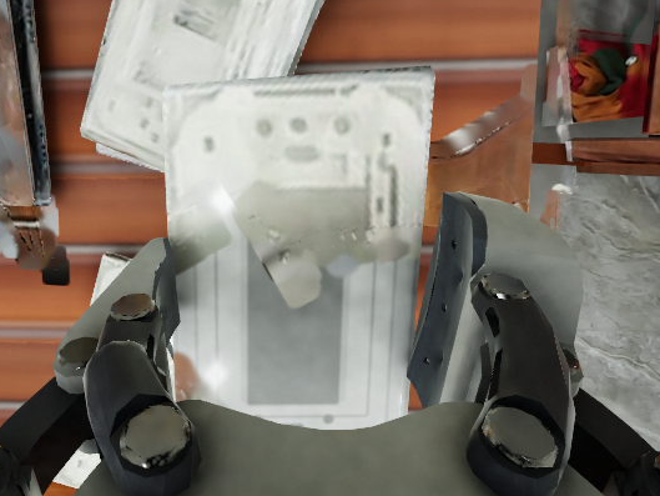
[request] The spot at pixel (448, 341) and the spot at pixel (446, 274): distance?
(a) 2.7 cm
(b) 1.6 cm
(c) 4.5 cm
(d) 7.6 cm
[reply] (b) 1.6 cm
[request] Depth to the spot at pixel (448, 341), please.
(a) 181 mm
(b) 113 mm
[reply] (b) 113 mm
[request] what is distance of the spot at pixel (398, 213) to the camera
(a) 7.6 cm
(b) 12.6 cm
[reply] (b) 12.6 cm
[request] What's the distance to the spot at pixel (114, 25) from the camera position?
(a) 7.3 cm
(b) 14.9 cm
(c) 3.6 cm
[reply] (b) 14.9 cm
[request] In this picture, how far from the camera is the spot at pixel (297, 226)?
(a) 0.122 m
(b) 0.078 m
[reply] (a) 0.122 m
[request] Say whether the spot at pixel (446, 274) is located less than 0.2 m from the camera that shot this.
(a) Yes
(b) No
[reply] (a) Yes
